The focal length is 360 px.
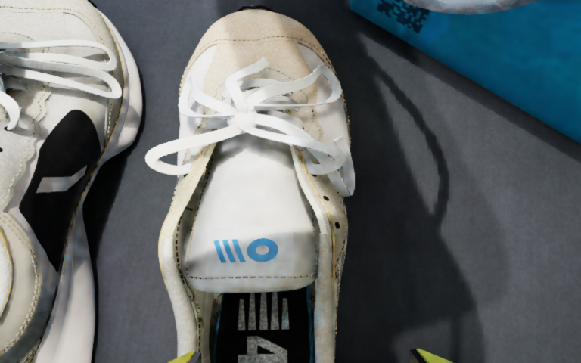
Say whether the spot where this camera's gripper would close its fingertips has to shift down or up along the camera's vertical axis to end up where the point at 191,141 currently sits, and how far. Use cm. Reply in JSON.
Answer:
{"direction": "up", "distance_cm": 8.1}

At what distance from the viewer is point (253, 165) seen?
0.619ft

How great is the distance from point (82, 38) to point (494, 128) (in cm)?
30.8

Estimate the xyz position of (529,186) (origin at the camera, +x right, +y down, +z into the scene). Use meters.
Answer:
(0.180, 0.004, 0.270)

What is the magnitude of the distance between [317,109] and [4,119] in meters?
0.170

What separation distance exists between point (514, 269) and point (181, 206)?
0.766 ft

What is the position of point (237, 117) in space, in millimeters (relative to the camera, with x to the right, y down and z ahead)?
(-26, -31, 177)

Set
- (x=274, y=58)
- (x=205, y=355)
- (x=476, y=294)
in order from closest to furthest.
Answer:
1. (x=205, y=355)
2. (x=274, y=58)
3. (x=476, y=294)

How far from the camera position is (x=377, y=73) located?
0.295 metres

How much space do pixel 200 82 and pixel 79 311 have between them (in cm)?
16.8

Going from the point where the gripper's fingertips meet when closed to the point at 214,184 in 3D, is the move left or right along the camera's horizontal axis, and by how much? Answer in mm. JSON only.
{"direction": "left", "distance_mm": 44}

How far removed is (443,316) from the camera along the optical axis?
24.9cm

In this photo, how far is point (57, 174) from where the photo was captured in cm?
20.5

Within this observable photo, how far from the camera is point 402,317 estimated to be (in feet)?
0.816

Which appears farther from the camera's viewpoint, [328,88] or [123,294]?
[123,294]

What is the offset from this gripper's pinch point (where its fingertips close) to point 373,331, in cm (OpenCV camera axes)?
(5.3, 4.1, 13.8)

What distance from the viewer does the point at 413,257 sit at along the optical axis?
0.848ft

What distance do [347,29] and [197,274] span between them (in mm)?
241

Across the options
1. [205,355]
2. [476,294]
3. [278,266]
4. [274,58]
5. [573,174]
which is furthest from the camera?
[573,174]

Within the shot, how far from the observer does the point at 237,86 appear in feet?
0.587

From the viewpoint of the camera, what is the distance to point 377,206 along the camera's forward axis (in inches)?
10.55

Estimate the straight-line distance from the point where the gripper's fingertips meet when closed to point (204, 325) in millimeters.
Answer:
117

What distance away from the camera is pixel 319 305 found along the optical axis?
0.553 feet

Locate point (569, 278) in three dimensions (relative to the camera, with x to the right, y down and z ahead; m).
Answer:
(0.197, 0.069, 0.254)

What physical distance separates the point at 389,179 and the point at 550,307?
5.49 inches

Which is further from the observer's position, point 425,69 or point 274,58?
point 425,69

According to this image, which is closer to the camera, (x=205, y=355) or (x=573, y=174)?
(x=205, y=355)
